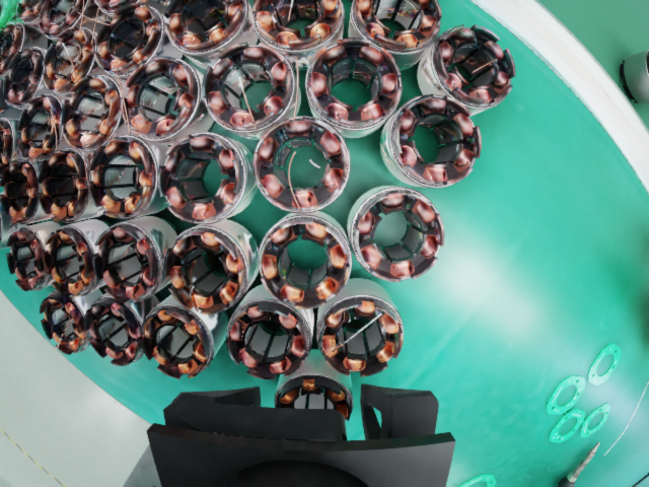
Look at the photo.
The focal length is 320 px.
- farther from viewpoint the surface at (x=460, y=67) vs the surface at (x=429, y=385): surface at (x=429, y=385)
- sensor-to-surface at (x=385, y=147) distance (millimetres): 148
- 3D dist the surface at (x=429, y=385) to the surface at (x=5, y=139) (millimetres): 335
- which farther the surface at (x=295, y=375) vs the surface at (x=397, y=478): surface at (x=295, y=375)
